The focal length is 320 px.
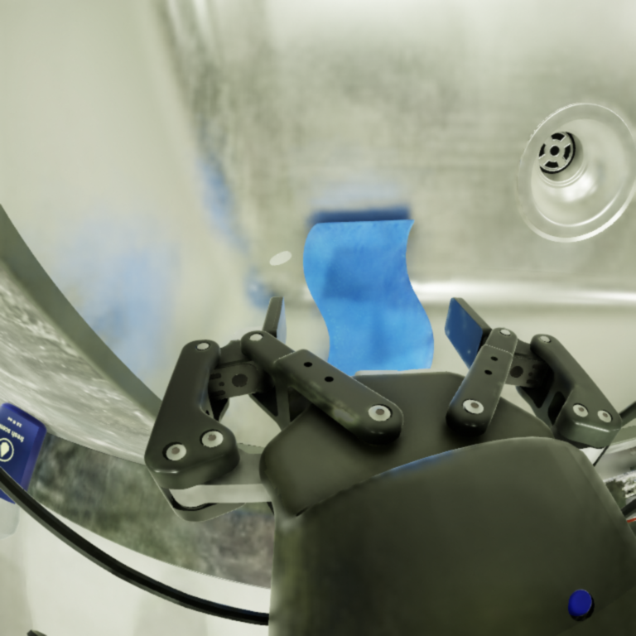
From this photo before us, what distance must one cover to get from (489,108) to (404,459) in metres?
0.19

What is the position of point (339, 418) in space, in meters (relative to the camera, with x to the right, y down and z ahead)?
(0.005, 0.025, 0.078)

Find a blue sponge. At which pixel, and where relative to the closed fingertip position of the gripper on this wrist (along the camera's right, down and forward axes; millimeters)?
(363, 329), offset (2, 15, 25)

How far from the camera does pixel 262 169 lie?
0.18m

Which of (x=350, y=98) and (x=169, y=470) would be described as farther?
(x=350, y=98)

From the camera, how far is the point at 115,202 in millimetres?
112

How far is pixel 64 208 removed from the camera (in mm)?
85

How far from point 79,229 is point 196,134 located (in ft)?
0.32

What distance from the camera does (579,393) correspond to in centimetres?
8.0

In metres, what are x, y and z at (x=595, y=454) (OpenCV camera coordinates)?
(0.088, 0.043, 0.069)

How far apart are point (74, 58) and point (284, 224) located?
0.17 m

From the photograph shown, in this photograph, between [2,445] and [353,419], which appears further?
[2,445]

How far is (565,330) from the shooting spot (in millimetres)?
220

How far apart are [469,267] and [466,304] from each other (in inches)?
3.92

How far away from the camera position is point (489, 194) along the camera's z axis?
186 millimetres

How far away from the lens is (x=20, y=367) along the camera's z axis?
12.6cm

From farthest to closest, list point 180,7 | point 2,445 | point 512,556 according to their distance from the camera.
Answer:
point 2,445 → point 180,7 → point 512,556

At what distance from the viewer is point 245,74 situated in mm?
137
